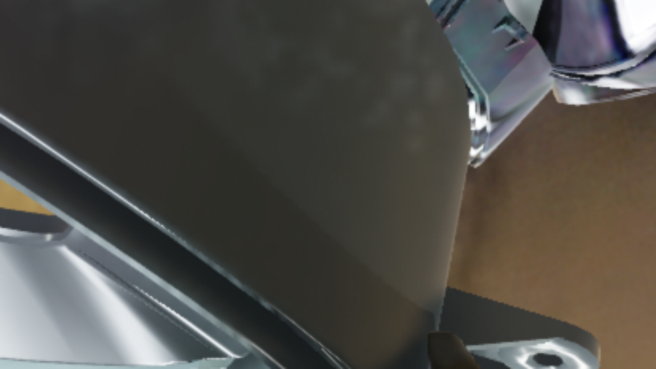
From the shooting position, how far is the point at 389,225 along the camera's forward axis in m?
0.100

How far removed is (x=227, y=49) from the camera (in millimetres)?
87

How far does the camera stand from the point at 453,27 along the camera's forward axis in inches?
12.65

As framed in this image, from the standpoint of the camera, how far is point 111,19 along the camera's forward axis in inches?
3.19

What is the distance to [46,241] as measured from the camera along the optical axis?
0.151 meters

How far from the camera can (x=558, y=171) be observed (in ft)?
1.743

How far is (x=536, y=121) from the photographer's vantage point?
1.818 feet

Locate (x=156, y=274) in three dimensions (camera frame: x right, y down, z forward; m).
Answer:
(-0.013, 0.007, 0.081)

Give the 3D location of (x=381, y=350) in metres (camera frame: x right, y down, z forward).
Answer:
(0.005, 0.015, 0.096)

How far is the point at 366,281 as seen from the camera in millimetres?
95

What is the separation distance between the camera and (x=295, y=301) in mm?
86
